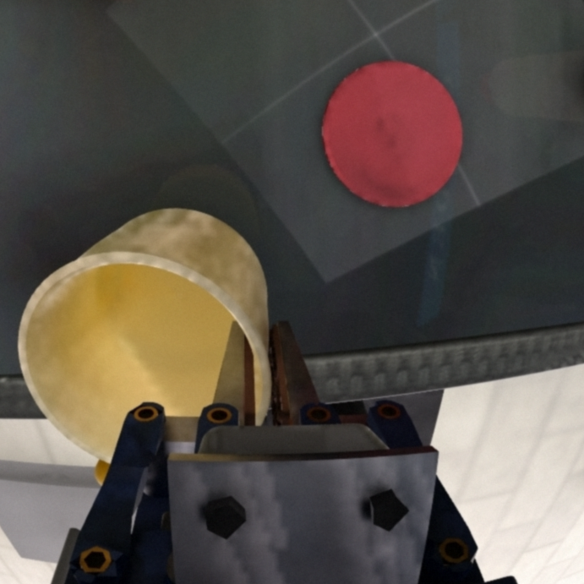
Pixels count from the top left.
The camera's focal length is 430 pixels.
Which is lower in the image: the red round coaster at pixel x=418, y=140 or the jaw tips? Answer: the jaw tips
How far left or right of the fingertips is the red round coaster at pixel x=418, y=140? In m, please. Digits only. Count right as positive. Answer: +0.097
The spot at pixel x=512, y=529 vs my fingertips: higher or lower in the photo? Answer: lower
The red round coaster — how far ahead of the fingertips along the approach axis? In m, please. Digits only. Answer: 0.107
